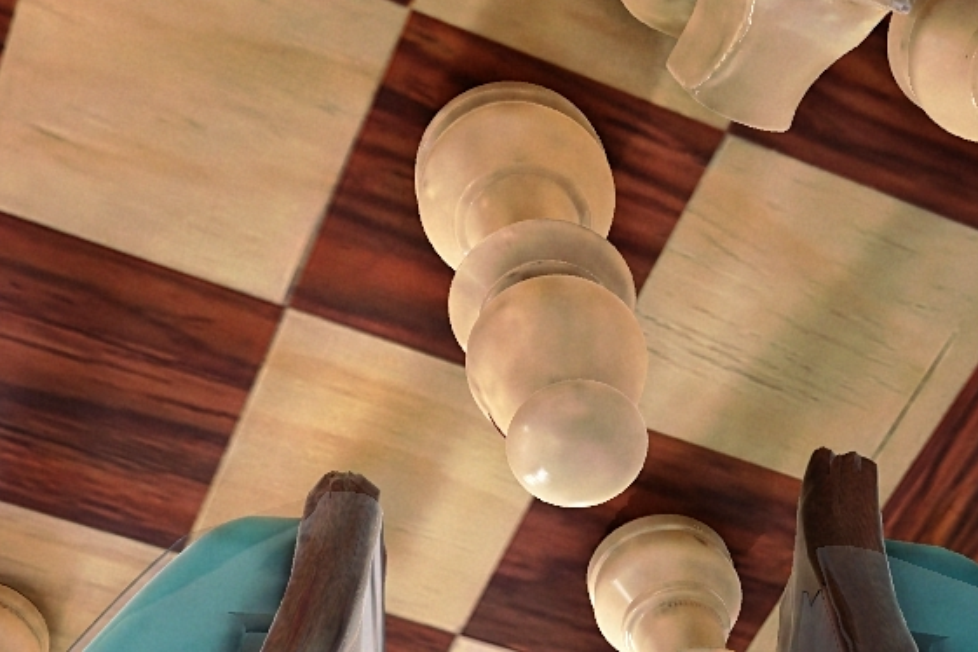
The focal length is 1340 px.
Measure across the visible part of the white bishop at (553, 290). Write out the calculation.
Physical size: about 1.3 cm
Edges: (450, 320), (628, 269)
Size in pixels = sqrt((628 - 450)^2 + (320 - 269)^2) = 185 px
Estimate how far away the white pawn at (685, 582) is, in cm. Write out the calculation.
Physical size: about 1.5 cm
Edges: (587, 582), (740, 582)
Size in pixels = 740 - 587 = 153 px
Depth = focal length * physical size / size in pixels = 1340 * 1.5 / 153 = 13.1 cm
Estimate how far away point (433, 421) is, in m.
0.130
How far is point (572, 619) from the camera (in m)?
0.142
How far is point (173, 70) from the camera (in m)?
0.114
